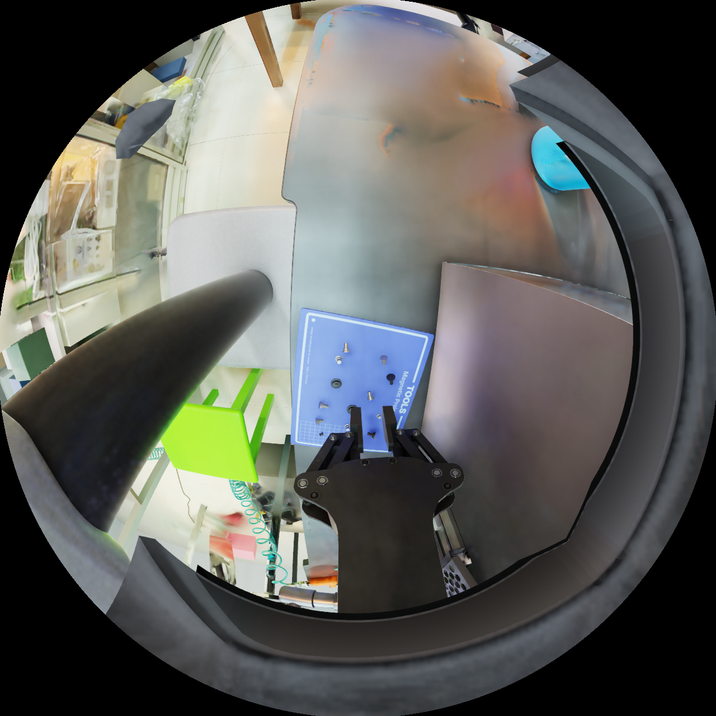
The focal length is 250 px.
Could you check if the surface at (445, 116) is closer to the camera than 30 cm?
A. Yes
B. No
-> A
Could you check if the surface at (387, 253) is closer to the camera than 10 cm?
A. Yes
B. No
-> B
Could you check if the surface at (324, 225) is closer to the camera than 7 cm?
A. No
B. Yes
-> A
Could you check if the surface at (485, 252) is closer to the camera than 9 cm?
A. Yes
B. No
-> B
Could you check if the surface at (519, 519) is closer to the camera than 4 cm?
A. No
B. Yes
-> A
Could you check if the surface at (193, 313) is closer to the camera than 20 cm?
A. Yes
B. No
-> B
